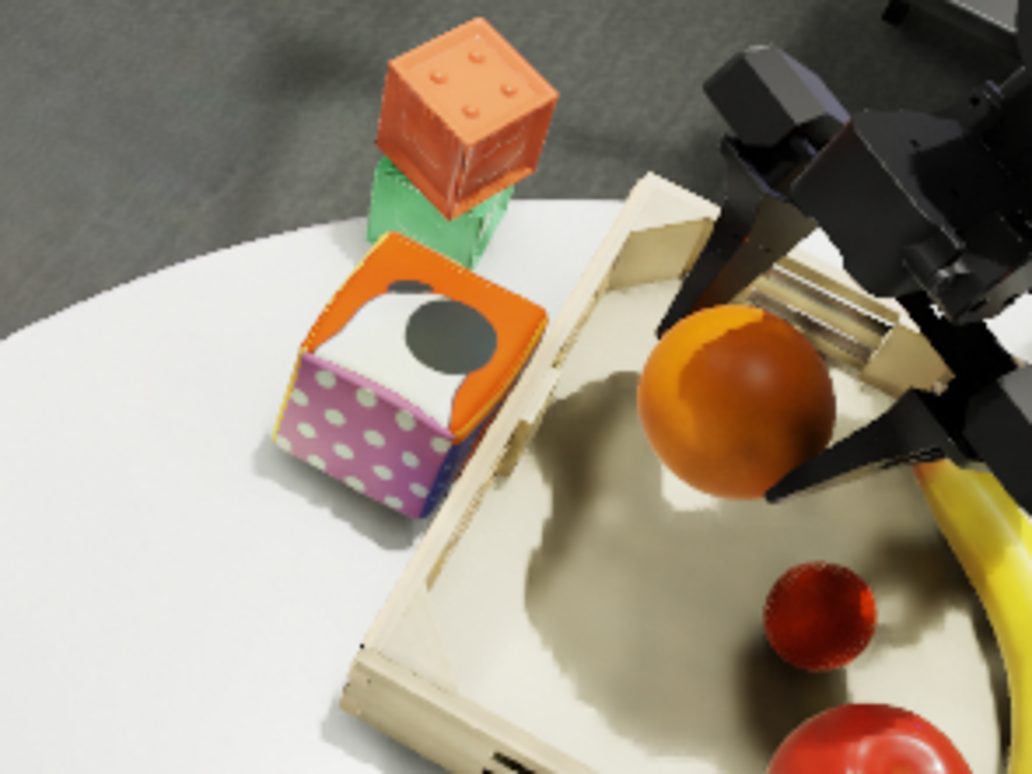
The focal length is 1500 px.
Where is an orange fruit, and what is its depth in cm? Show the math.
Position in the image: (739, 379)
Edges: (658, 458), (807, 342)
Size in the image = √((807 - 658)² + (458 - 342)²) = 189 px
Actual size ≈ 6.6 cm
Distance = focal length × actual size / size in the image = 1500 × 6.6 / 189 = 52.4 cm
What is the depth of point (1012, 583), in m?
0.636
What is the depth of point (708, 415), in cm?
51.6
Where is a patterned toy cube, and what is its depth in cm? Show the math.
Position in the image: (369, 358)
Edges: (344, 482), (463, 266)
Size in the image = √((463 - 344)² + (482 - 266)²) = 247 px
Actual size ≈ 10.5 cm
Distance = focal length × actual size / size in the image = 1500 × 10.5 / 247 = 63.8 cm
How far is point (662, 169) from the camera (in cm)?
176.9
